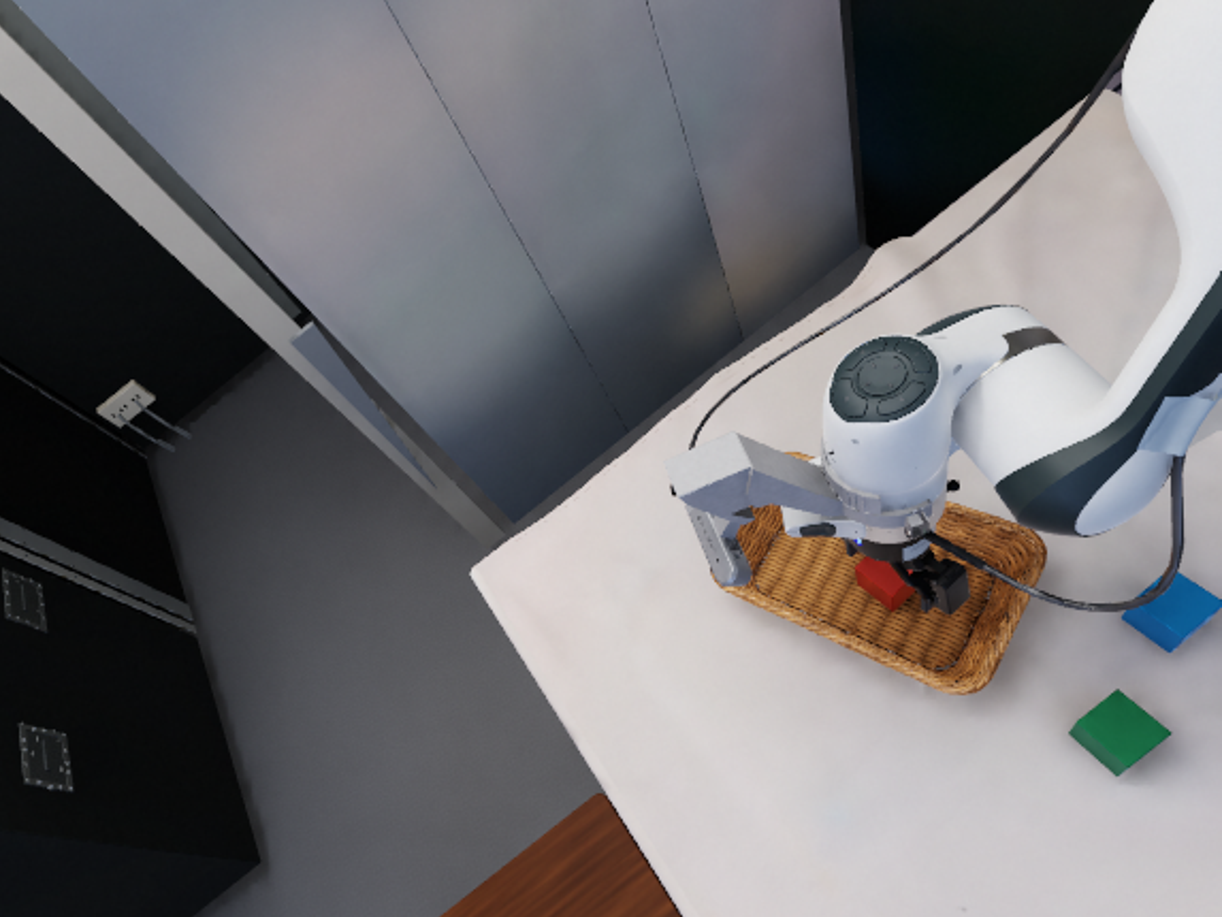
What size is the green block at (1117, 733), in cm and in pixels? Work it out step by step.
Physical size: about 6.2 cm
Endpoints: (1096, 758), (1141, 708)
Size in pixels = sqrt((1141 - 1096)^2 + (758 - 708)^2) = 67 px
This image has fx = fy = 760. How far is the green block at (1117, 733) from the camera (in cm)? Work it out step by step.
Distance from the camera = focal length * physical size / size in pixels = 760 * 6.2 / 67 = 70.3 cm
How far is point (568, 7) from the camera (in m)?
1.238
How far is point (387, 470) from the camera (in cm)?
233.8
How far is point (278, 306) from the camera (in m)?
1.313
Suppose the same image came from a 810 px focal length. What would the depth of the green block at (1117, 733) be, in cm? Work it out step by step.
Distance from the camera = focal length * physical size / size in pixels = 810 * 6.2 / 67 = 75.0 cm
